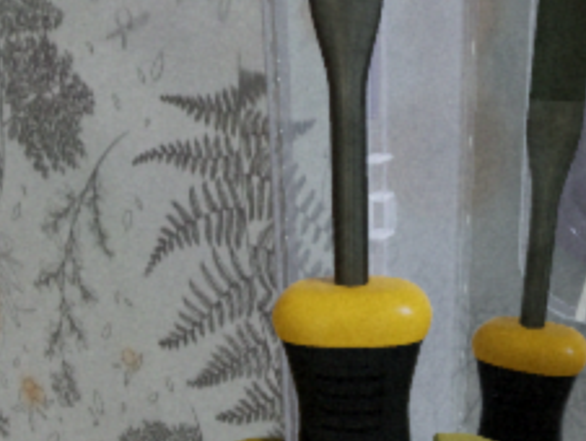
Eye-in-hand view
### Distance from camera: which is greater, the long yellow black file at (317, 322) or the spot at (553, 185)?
the spot at (553, 185)

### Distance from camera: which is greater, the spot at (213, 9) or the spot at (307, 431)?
the spot at (213, 9)

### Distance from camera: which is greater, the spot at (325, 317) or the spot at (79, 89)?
the spot at (79, 89)

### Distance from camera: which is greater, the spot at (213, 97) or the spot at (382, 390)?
the spot at (213, 97)

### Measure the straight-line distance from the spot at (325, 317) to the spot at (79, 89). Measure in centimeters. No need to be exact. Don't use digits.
twenty-five centimetres

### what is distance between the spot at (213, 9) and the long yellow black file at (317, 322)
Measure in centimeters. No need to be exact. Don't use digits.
twenty-one centimetres

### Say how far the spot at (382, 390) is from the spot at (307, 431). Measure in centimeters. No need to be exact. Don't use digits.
one centimetre

